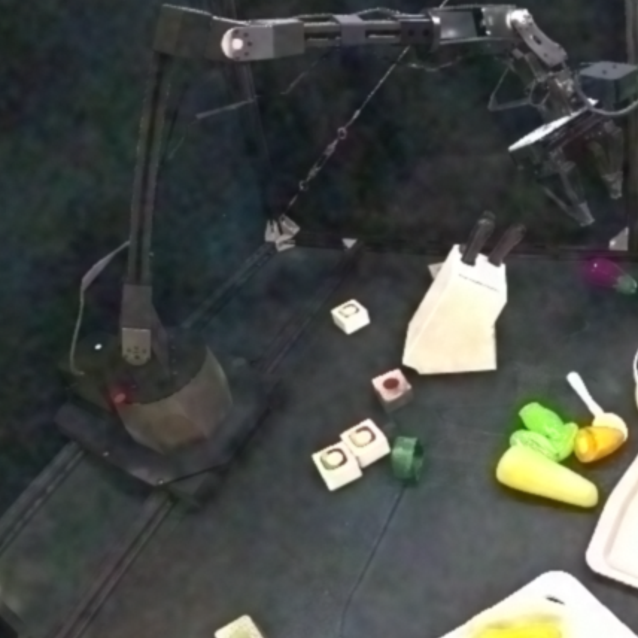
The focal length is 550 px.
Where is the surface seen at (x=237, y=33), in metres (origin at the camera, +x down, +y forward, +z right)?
(-0.221, 0.403, -0.076)

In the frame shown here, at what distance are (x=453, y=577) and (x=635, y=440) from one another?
222mm

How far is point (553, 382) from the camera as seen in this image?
0.57 metres

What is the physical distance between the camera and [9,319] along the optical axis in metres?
0.61

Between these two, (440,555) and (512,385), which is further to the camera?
(512,385)

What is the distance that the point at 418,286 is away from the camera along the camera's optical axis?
789mm

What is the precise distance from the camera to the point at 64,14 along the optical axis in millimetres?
563

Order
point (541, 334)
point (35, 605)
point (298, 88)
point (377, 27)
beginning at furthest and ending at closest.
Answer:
point (298, 88), point (541, 334), point (35, 605), point (377, 27)

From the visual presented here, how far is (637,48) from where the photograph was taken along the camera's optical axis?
0.51 metres

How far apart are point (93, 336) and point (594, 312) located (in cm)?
65.9

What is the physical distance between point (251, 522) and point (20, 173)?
497 millimetres

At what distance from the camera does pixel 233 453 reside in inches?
22.47

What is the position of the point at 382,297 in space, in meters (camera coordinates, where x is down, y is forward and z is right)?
(-0.031, 0.791, 0.091)

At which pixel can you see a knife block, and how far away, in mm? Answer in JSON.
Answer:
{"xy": [471, 313], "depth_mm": 569}

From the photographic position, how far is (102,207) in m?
0.70

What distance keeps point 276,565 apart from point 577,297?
494 millimetres

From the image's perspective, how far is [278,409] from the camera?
26.01 inches

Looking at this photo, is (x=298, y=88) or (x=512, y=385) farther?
(x=298, y=88)
